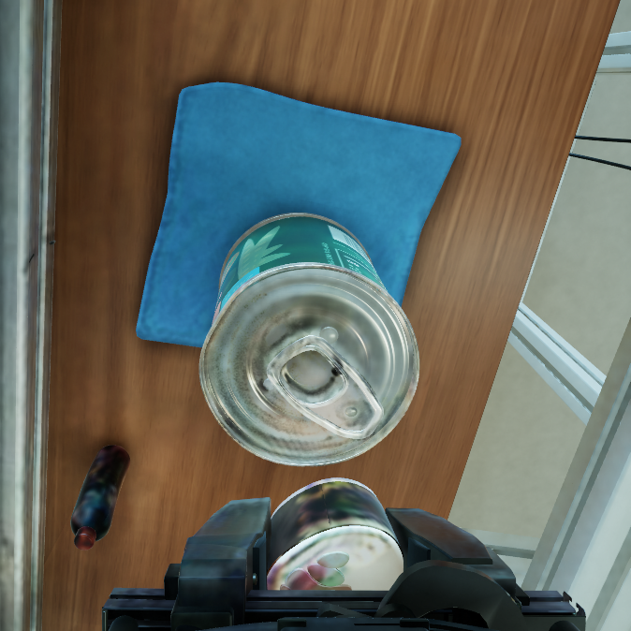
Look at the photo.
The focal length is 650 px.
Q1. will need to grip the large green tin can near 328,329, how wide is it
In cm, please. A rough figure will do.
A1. 7

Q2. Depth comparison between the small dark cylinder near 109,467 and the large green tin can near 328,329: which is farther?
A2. small dark cylinder

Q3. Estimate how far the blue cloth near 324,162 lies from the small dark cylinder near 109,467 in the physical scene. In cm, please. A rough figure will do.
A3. 16

